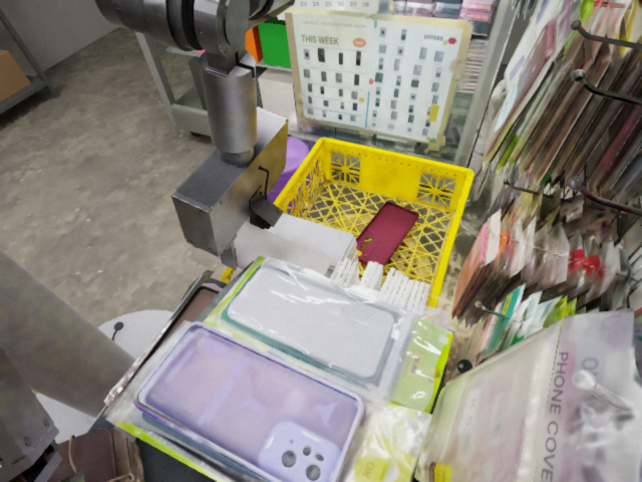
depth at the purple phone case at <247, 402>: 296 millimeters
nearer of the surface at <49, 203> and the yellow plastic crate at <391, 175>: the yellow plastic crate at <391, 175>
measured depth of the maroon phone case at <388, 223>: 765 millimeters
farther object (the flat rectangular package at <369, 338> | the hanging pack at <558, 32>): the hanging pack
